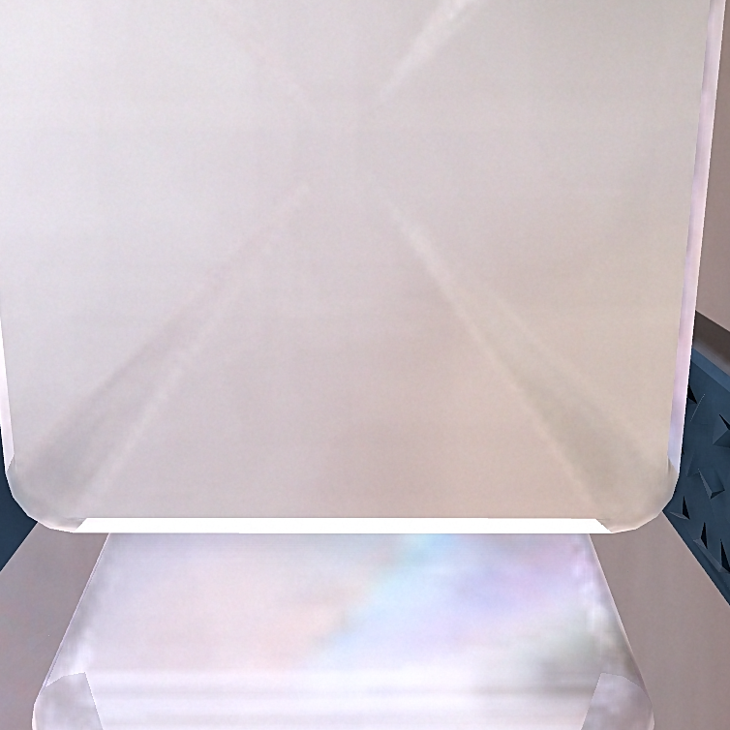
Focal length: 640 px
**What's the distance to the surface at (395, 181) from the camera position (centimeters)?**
From where the picture was taken, the surface at (395, 181) is about 4.4cm away.

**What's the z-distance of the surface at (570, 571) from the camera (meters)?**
The surface at (570, 571) lies at roughly 0.068m from the camera.

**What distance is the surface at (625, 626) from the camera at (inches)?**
The z-distance from the camera to the surface at (625, 626) is 8.9in.

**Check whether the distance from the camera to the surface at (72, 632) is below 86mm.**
yes

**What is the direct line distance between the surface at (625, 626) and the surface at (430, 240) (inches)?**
A string stretched from the surface at (625, 626) to the surface at (430, 240) would measure 8.9in.

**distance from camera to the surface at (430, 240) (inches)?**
The surface at (430, 240) has a depth from the camera of 1.8in.

